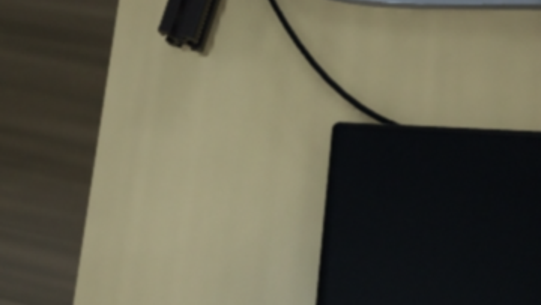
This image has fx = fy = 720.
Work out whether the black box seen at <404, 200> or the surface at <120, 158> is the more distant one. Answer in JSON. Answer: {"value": "surface at <120, 158>"}
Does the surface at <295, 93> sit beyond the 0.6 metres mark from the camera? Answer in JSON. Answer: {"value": false}
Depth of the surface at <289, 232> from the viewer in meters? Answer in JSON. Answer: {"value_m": 0.458}
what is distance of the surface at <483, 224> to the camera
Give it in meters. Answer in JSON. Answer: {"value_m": 0.386}
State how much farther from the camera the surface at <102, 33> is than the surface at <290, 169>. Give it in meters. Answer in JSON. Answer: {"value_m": 0.906}
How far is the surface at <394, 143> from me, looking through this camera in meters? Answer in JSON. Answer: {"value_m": 0.407}
